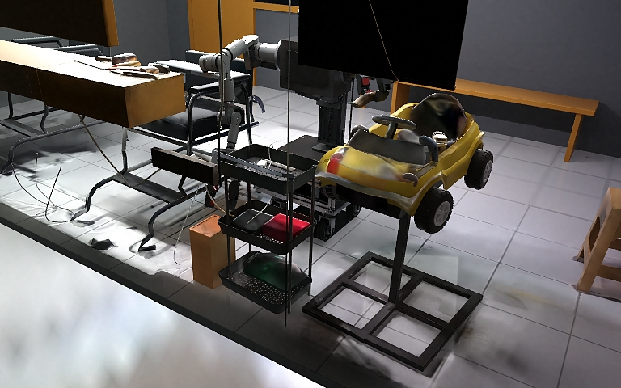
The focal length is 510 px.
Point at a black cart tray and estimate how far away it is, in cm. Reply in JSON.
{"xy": [280, 185], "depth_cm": 196.8}
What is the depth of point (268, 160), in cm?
227.0
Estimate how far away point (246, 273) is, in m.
2.45
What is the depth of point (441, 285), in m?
2.46
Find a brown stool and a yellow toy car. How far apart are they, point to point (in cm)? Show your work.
Brown stool: at (605, 238), depth ≈ 236.4 cm
Yellow toy car: at (412, 175), depth ≈ 165.9 cm
Offset in the image plane ≈ 106.7 cm
Depth offset = 236.4 - 165.9 = 70.5 cm
Distance = sqrt(offset in the image plane^2 + depth offset^2) = sqrt(106.7^2 + 70.5^2) = 127.9 cm
